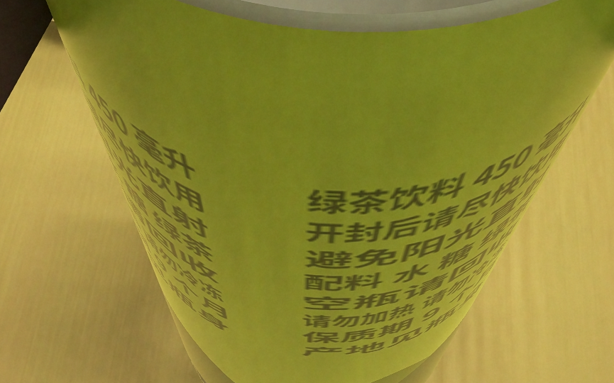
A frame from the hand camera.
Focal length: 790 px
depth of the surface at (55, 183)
roughly 9.6 in
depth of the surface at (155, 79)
roughly 2.5 in
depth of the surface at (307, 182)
roughly 2.8 in
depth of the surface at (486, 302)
roughly 9.1 in
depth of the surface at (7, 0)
roughly 2.8 in
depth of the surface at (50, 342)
roughly 8.7 in
